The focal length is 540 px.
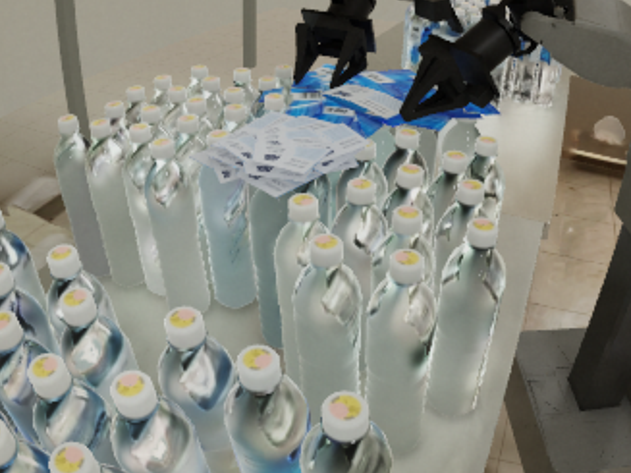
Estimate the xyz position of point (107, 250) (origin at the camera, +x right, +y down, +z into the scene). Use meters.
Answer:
(-0.301, 0.024, 0.751)

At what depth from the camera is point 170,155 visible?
61.7cm

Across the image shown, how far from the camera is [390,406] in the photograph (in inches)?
19.65

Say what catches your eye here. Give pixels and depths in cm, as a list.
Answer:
- unlabelled bottle (456, 389): 55.4 cm

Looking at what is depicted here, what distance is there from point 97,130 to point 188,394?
414 mm

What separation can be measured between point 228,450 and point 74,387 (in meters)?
0.142

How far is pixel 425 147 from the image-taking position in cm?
72.0

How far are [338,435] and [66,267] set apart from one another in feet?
0.884

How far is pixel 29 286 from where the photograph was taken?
52.7cm

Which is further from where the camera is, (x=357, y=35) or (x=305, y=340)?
(x=357, y=35)

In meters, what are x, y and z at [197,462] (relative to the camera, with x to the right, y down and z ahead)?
(-0.089, 0.159, 0.363)

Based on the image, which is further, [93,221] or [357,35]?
[93,221]

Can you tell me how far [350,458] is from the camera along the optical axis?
315mm

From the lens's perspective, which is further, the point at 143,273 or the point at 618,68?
the point at 143,273

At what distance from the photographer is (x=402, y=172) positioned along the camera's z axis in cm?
55.1

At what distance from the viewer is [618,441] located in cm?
112.2

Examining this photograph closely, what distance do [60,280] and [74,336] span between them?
6.2 centimetres

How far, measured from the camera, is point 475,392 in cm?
56.8
